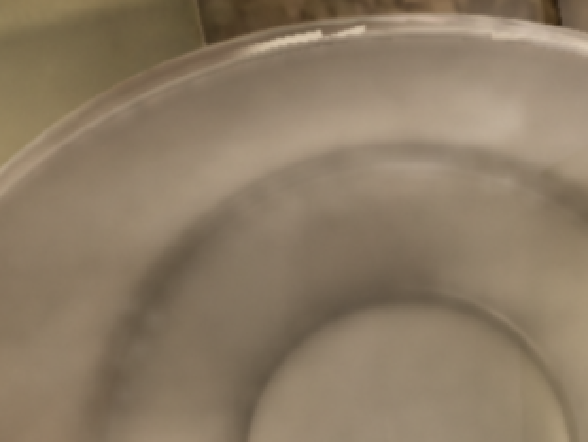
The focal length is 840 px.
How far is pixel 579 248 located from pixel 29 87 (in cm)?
33.5

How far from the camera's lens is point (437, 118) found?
16.0 centimetres

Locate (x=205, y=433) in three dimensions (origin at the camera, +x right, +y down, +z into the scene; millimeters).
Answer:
(-20, 48, 198)

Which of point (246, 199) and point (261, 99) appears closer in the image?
point (261, 99)

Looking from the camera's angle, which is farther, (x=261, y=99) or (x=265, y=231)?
(x=265, y=231)

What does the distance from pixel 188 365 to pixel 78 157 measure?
8.2cm

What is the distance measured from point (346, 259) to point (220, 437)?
0.050 metres

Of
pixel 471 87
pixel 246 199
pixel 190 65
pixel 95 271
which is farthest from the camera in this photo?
pixel 246 199

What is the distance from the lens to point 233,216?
0.625 ft

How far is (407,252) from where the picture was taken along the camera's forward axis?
18.9cm

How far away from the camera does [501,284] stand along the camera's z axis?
18.8 centimetres

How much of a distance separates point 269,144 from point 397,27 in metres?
0.054

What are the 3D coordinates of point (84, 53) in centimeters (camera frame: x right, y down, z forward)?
(-10.8, -8.7, 43.8)

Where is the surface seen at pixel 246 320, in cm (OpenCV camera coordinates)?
(-1.0, 2.2, 19.4)

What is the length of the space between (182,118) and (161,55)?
12.41 inches

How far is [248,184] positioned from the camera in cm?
18.5

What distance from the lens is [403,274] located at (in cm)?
18.9

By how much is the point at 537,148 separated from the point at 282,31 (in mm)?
72

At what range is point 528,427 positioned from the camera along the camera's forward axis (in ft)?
0.517

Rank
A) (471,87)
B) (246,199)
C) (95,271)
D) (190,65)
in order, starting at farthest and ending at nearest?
(246,199), (95,271), (471,87), (190,65)

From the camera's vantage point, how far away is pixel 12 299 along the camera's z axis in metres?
0.148

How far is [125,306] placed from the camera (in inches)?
7.53
